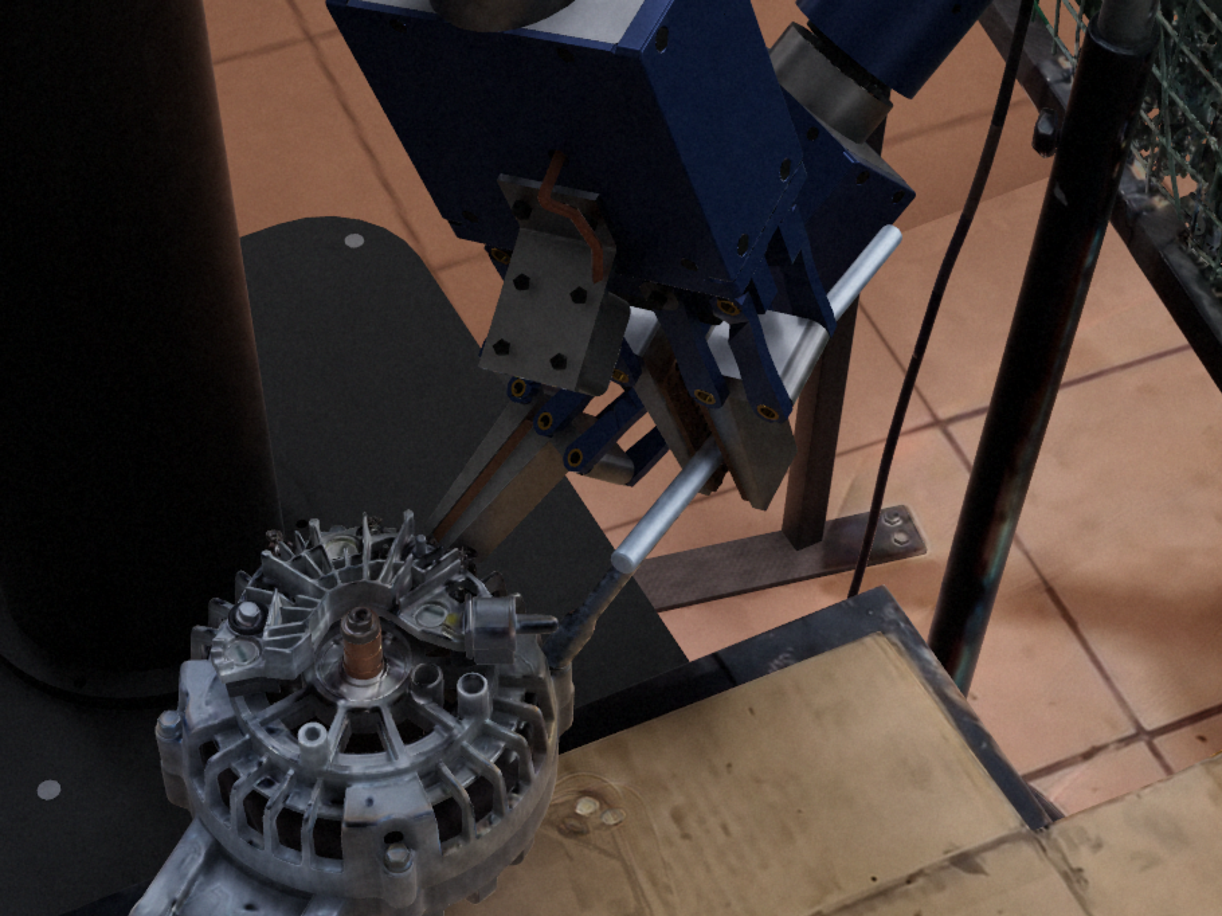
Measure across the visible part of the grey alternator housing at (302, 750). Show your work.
Real size ≈ 12.8 cm
Edge pixels: (178, 700), (532, 843)
Size in the image = √((532 - 178)² + (843 - 700)²) = 382 px
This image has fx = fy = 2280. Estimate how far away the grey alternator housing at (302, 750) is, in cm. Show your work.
Depth = focal length · real size / size in the image = 2280 · 12.8 / 382 = 76.4 cm
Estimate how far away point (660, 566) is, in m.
1.79
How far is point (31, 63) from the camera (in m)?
0.91
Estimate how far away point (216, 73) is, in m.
2.14
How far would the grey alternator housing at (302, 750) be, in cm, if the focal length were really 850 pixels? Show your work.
Depth = focal length · real size / size in the image = 850 · 12.8 / 382 = 28.5 cm
